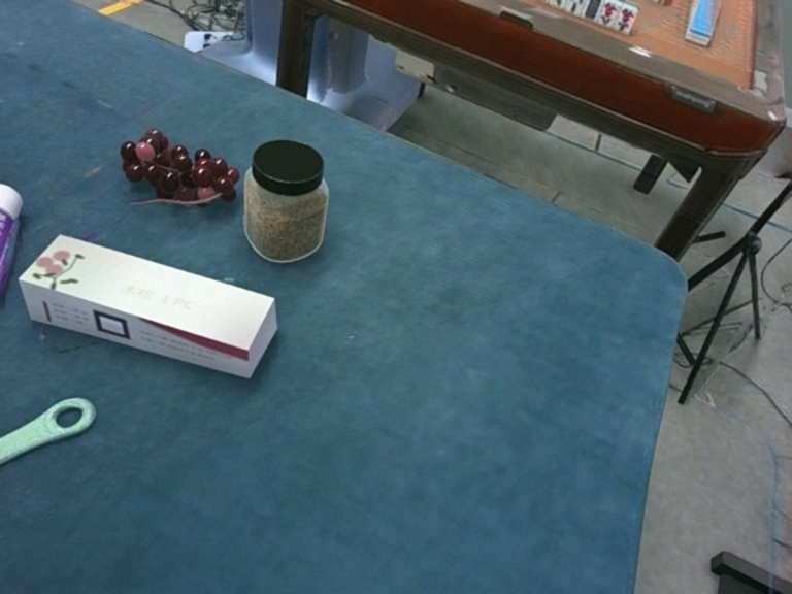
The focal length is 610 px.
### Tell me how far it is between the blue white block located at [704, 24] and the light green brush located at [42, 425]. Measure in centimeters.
135.3 centimetres.

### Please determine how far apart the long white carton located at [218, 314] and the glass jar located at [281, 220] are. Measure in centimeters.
11.1 centimetres.

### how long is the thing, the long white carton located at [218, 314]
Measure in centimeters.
19.9 centimetres.

